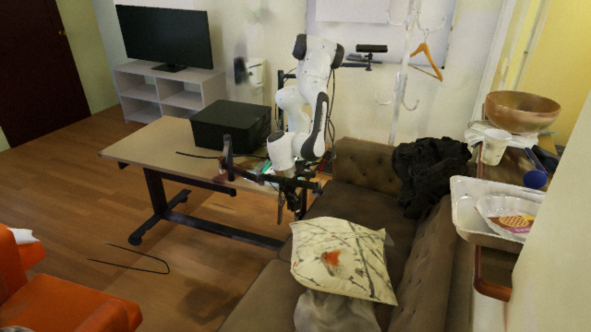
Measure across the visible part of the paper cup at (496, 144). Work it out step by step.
Real size ≈ 13.2 cm
Endpoints: (494, 164), (498, 129)
Size in pixels = sqrt((498 - 494)^2 + (164 - 129)^2) = 35 px
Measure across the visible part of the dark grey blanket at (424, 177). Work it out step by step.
Real size ≈ 35.9 cm
Endpoints: (400, 181), (468, 171)
Size in pixels = sqrt((468 - 400)^2 + (181 - 171)^2) = 69 px
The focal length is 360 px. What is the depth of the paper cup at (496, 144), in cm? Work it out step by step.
Distance = focal length * real size / size in pixels = 360 * 13.2 / 35 = 135.8 cm
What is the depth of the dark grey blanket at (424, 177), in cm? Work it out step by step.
Distance = focal length * real size / size in pixels = 360 * 35.9 / 69 = 187.3 cm
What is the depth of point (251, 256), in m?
2.342
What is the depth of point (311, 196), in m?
2.922
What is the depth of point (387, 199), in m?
2.145
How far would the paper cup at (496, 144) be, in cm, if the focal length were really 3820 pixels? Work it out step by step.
Distance = focal length * real size / size in pixels = 3820 * 13.2 / 35 = 1440.7 cm
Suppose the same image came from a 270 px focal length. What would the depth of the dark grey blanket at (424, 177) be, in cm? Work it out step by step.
Distance = focal length * real size / size in pixels = 270 * 35.9 / 69 = 140.5 cm
